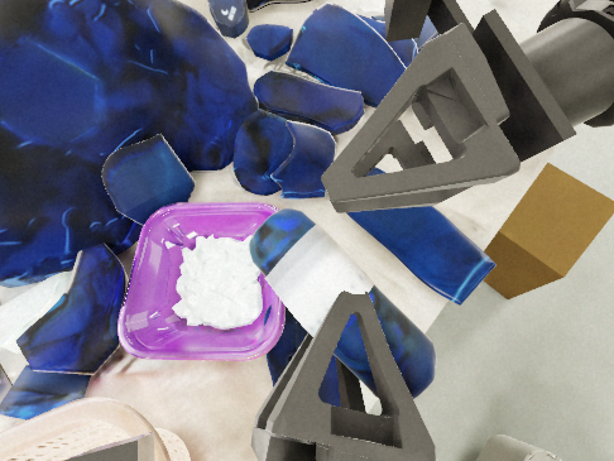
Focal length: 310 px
what depth is the dark blue cloth at 99,301 at
A) 6.8 inches
B) 14.5 inches
C) 30.7 inches
Answer: B)
Give me the difference in range between the point at 468,312 and the point at 343,174, the first being farther.
A) 322.2 inches
B) 155.0 inches
C) 35.9 inches
D) 74.6 inches
Answer: C)
Compute the depth of the point at 9,349 in camera coordinates.
A) 7.2 inches
B) 15.0 inches
C) 3.5 inches
D) 1.7 inches
Answer: B)
Is the banded roll at 279,248 nearer the camera than the point at 579,149 is?
A) No
B) Yes
Answer: B)
whether the point at 599,249 is farther from the viewer than the point at 364,438
A) No
B) Yes
Answer: B)
What is the depth value of the point at 490,284?
A) 23.5 inches
B) 42.5 inches
Answer: B)
